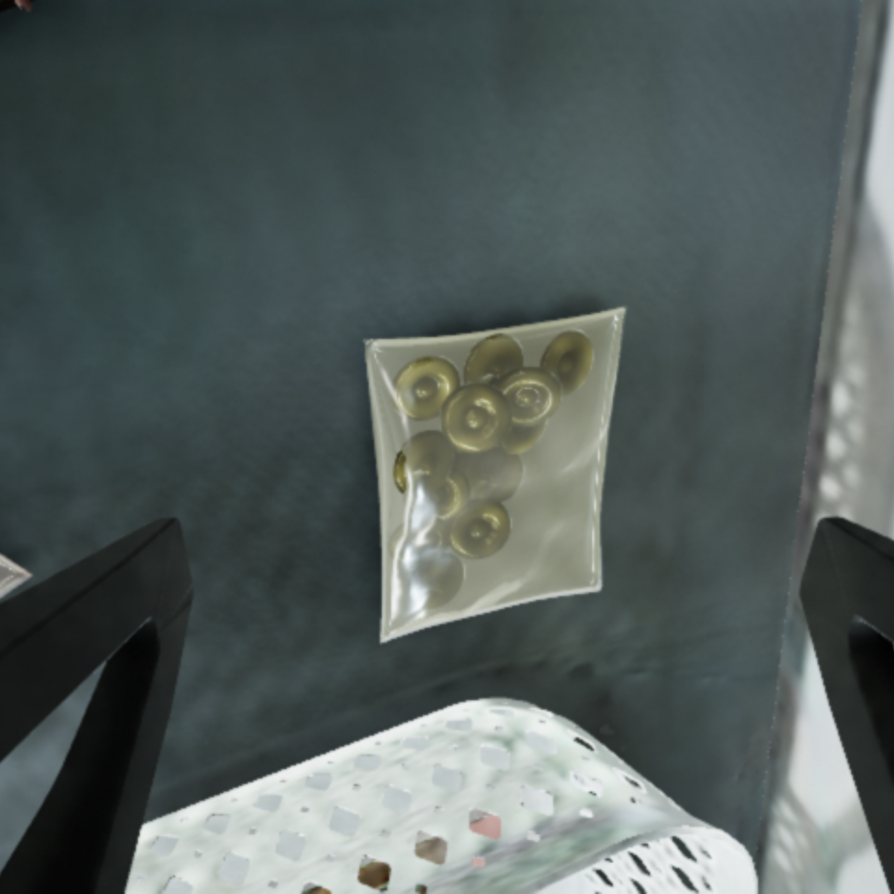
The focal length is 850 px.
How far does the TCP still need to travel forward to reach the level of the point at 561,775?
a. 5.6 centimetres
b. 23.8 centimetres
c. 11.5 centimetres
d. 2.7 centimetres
d. 2.7 centimetres

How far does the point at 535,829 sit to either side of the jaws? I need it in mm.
11 millimetres to the right

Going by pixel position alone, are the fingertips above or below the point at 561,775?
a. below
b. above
b. above

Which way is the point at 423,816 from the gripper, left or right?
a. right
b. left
b. left

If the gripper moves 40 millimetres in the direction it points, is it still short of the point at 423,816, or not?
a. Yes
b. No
b. No

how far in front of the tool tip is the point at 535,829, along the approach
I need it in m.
0.012 metres

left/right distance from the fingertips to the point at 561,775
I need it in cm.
1.8 centimetres to the right

